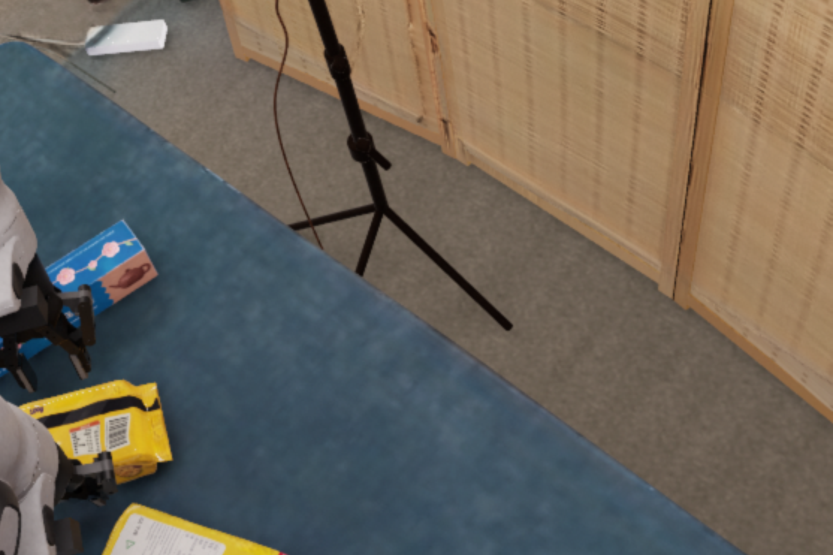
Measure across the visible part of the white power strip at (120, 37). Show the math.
Real size ≈ 17.6 cm
Edge pixels: (85, 41), (165, 33)
Size in the image = √((165 - 85)² + (41 - 33)²) = 80 px
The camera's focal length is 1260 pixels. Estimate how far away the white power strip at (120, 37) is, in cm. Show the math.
Depth = focal length × real size / size in the image = 1260 × 17.6 / 80 = 277.2 cm
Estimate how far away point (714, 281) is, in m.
1.93
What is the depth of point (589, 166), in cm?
198.9
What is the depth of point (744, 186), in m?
1.70
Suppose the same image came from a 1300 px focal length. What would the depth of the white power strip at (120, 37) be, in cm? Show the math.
Depth = focal length × real size / size in the image = 1300 × 17.6 / 80 = 286.0 cm
